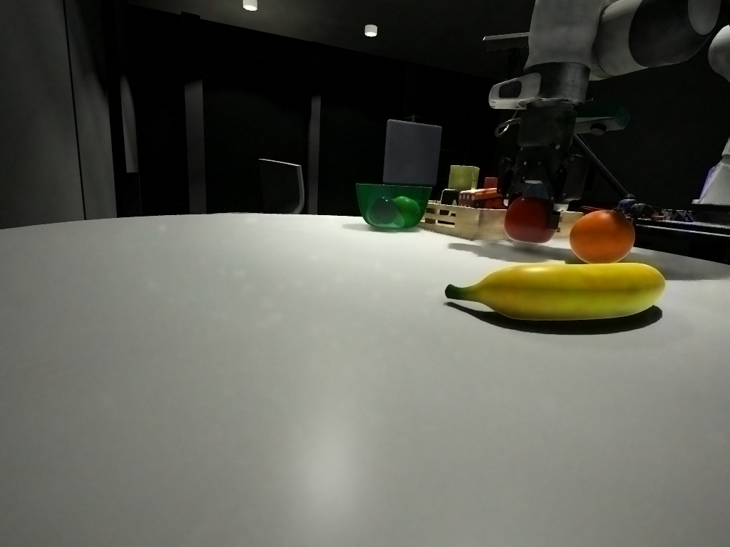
the orange fruit at [587, 233] camera distance - 18.5 inches
sensor-to-yellow green block at [464, 179] distance - 33.9 inches
depth reading for the red fruit at [532, 228] - 22.4 inches
camera proximity the spot at [77, 238] vs the yellow banana at [540, 285] - the yellow banana at [540, 285]
range the spot at [3, 278] to the spot at [562, 206] - 24.2 inches
the spot at [545, 129] distance from lens - 21.3 inches
